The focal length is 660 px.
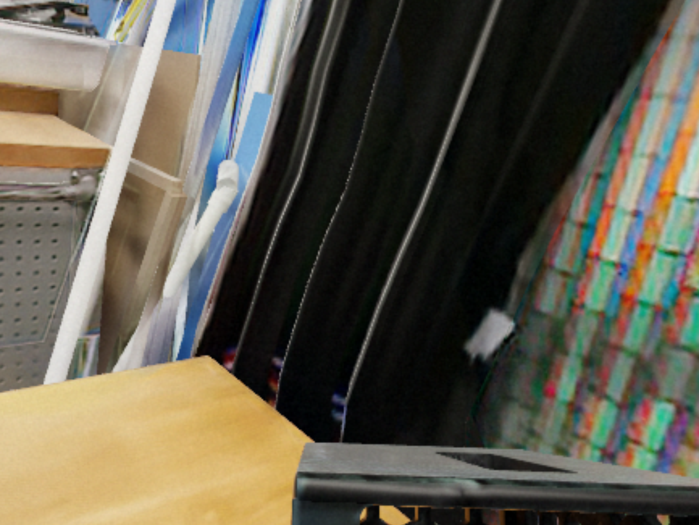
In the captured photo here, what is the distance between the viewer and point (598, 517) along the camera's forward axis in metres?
0.166

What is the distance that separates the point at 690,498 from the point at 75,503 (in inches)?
13.30

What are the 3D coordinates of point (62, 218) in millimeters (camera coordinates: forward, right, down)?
(998, -443, -67)

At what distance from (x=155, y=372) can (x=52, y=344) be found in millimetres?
628

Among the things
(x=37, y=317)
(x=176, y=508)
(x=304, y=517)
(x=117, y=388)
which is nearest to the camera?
(x=304, y=517)

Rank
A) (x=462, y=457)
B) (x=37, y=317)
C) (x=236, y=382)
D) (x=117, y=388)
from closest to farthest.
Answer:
(x=462, y=457) → (x=117, y=388) → (x=236, y=382) → (x=37, y=317)

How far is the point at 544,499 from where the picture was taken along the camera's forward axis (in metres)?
0.111

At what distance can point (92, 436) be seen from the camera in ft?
1.384

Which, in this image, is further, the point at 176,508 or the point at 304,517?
the point at 176,508

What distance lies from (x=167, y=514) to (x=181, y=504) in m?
0.012

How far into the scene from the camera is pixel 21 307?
1002mm

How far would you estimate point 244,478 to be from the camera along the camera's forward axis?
0.410 m

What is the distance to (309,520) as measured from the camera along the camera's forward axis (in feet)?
0.352

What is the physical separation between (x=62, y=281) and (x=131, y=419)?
660 millimetres

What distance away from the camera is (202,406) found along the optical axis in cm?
48.3

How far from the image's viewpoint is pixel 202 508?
377 mm

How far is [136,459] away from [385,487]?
1.117 feet

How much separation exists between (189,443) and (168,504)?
6.4 cm

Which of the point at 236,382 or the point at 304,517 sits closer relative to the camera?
the point at 304,517

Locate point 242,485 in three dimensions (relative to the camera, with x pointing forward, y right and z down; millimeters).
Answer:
(403, -66, 137)

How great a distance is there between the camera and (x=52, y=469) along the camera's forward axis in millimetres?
384

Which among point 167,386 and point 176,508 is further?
point 167,386

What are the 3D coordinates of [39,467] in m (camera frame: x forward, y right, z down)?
(0.383, -0.184, 0.121)
